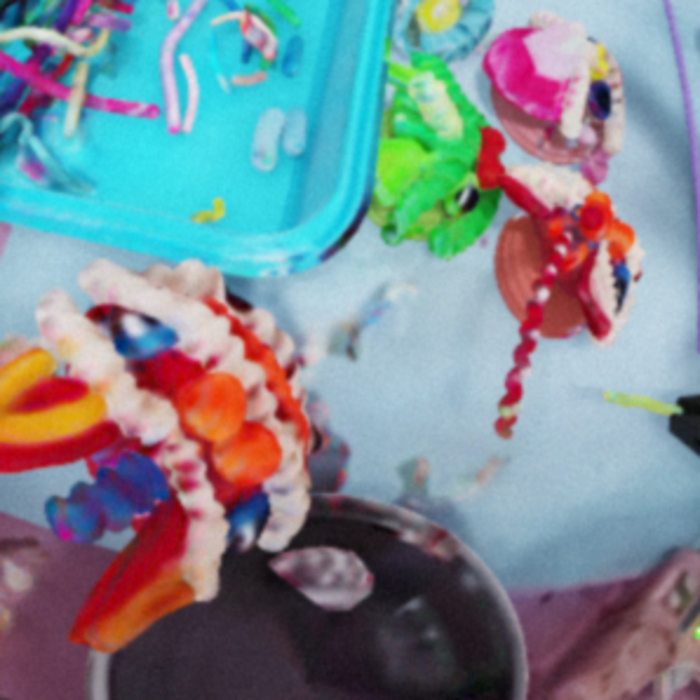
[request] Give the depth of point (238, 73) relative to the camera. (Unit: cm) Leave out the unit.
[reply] 25.5
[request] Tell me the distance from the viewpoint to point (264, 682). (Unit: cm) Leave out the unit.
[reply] 19.9
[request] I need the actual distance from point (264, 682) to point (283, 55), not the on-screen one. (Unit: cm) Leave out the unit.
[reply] 29.4
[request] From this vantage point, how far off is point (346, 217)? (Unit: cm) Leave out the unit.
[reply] 18.4
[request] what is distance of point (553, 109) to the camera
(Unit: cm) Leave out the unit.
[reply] 24.2
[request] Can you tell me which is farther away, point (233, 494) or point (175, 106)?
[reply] point (175, 106)
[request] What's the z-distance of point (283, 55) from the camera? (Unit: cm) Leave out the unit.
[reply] 26.1
